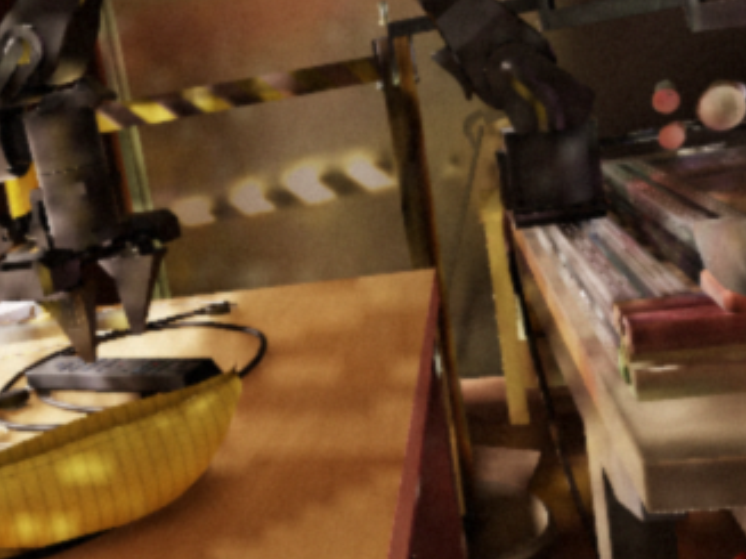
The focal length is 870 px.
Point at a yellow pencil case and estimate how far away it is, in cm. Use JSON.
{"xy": [53, 500], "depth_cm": 47.7}
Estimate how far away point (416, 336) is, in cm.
75.0
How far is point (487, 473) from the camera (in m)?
2.01
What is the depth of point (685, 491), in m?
0.34
